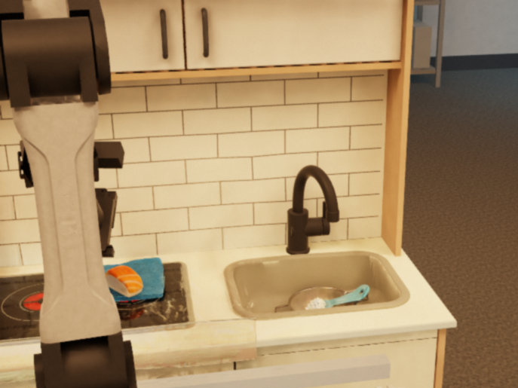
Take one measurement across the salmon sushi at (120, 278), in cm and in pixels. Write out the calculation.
Actual span: about 5.4 cm
Edges: (107, 271), (141, 289)
Apparent span = sqrt((141 - 107)^2 + (289 - 271)^2) = 38 px
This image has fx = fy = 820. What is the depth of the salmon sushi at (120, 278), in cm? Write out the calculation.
Distance = focal length * actual span / apparent span = 820 * 5.4 / 38 = 116.5 cm
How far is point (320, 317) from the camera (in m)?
1.069
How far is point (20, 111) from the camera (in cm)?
63.6
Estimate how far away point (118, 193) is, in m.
1.204
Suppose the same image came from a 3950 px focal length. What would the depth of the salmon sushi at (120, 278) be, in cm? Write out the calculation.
Distance = focal length * actual span / apparent span = 3950 * 5.4 / 38 = 561.3 cm
